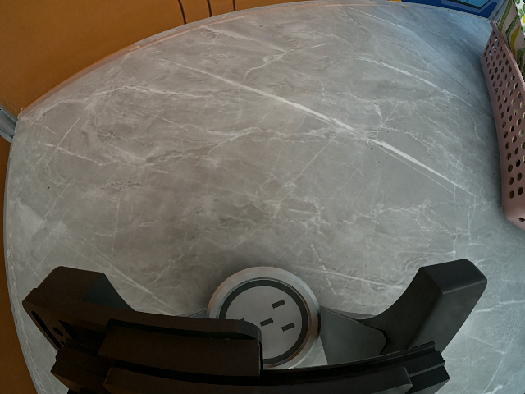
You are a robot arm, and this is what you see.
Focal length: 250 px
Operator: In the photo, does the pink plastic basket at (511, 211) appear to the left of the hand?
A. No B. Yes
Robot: A
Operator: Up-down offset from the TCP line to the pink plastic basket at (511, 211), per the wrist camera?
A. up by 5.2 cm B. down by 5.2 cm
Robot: A
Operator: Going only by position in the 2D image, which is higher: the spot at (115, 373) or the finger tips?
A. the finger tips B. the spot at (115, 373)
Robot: A
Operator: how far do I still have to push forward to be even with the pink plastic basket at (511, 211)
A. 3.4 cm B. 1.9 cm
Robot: A
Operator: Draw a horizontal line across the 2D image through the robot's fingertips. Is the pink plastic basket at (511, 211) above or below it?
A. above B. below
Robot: A
